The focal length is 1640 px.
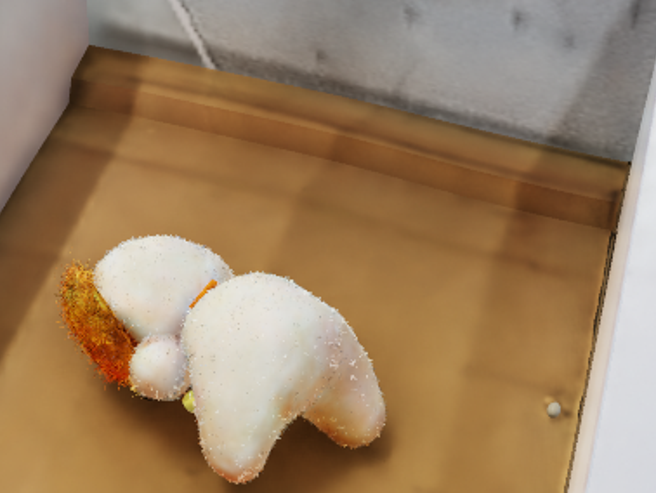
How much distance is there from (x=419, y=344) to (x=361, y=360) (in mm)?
39

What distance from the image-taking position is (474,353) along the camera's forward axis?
1.286 ft

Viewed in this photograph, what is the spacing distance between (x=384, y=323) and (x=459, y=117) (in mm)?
66

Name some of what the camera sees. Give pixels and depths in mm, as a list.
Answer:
- small white toy [167, 320]: 347 mm

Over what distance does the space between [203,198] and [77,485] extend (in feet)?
0.304

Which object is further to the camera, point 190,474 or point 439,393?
point 439,393

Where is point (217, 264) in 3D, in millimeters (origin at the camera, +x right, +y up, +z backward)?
(-24, -4, -362)

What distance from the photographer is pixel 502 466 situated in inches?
14.59

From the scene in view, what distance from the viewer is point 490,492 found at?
0.365m

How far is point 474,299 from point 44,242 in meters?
0.106

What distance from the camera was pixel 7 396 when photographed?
36.6cm

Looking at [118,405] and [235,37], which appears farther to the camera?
[235,37]

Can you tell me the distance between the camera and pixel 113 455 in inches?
14.05

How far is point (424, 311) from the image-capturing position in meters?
0.398

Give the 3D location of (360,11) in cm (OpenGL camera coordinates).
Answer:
(0.8, 5.9, -41.3)

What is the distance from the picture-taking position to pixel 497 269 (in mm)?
410

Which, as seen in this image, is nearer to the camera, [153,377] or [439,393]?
[153,377]

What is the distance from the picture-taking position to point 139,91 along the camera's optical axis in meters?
0.433
